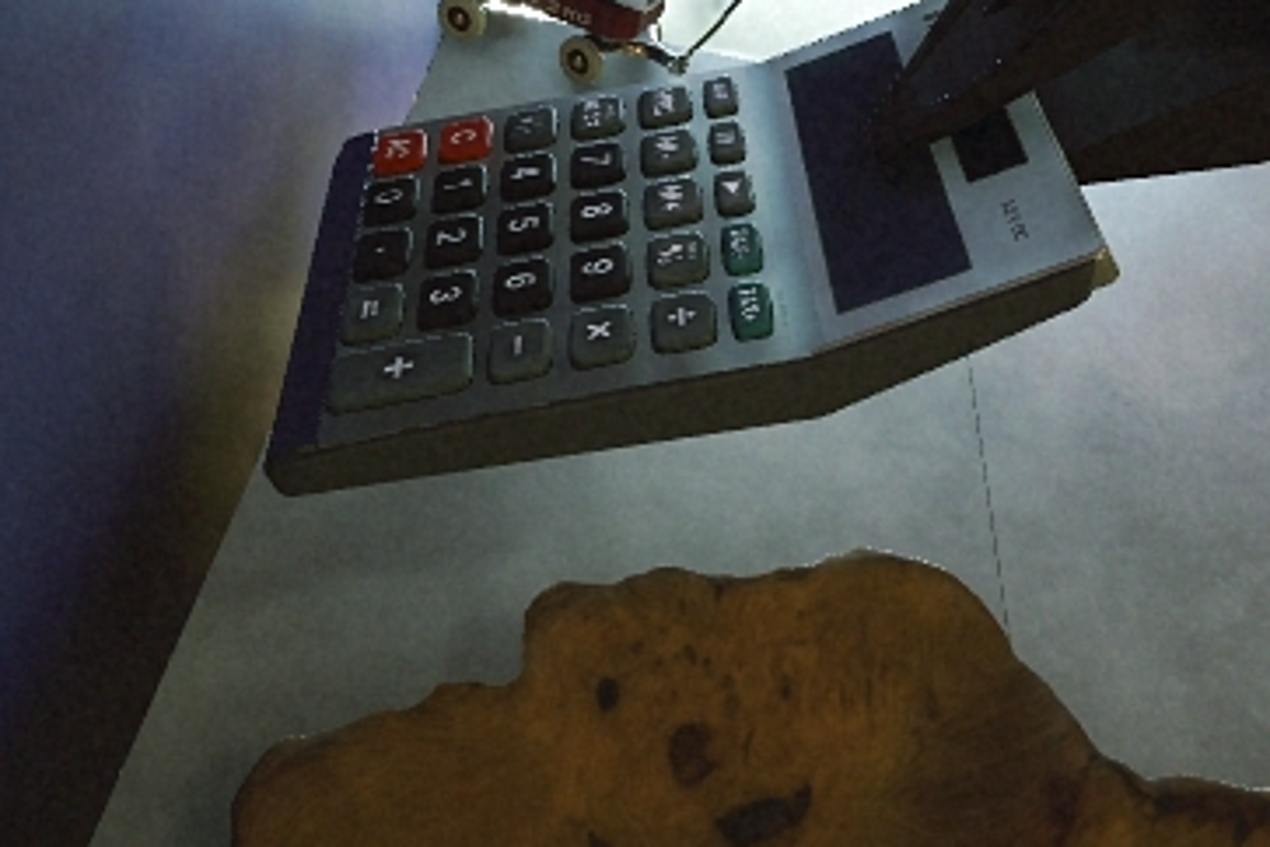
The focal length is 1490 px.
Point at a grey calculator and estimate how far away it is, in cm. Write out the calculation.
Location: (561, 257)
Opposite edges: (291, 349), (1066, 159)
Size in pixels = sqrt((1066 - 291)**2 + (349 - 159)**2) = 798 px
True size ~ 14.0 cm
Depth = focal length * true size / size in pixels = 1490 * 14.0 / 798 = 26.1 cm
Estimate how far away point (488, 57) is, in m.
0.639
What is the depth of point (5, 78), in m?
0.296
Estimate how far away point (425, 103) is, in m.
0.599
